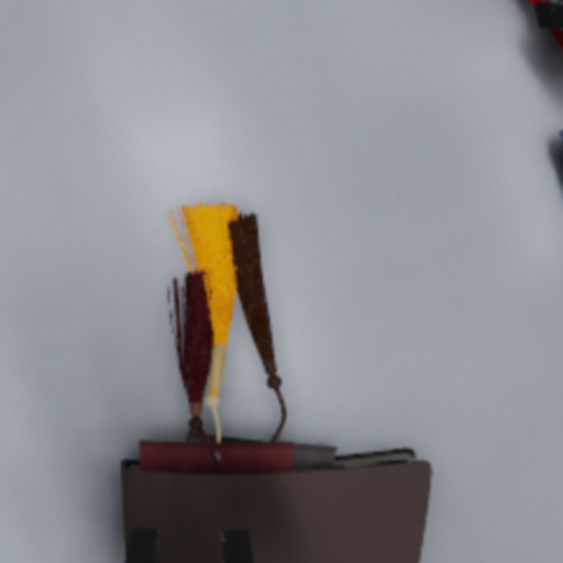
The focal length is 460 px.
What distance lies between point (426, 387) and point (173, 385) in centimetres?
12.8

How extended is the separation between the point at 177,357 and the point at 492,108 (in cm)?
22.0

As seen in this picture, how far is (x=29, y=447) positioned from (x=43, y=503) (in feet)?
0.106

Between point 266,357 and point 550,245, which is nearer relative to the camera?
point 266,357

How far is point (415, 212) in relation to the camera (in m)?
0.230

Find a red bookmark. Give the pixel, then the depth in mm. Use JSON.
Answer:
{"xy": [196, 333], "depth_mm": 206}

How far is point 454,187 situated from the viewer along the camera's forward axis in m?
0.234

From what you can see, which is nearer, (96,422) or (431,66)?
(96,422)

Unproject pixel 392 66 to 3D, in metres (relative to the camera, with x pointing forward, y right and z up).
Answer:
(0.230, 0.064, 0.115)

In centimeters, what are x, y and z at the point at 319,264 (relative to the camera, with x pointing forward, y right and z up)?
(22.1, 1.8, 0.8)

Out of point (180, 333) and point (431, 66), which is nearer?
point (180, 333)

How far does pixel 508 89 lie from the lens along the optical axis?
0.243 metres

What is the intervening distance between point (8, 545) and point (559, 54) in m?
0.452

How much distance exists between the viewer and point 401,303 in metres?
0.228

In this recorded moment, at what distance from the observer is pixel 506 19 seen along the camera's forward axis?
24.5 centimetres

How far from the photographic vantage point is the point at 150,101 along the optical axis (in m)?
0.208

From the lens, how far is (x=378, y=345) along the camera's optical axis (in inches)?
8.90

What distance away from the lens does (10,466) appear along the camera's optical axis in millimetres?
196
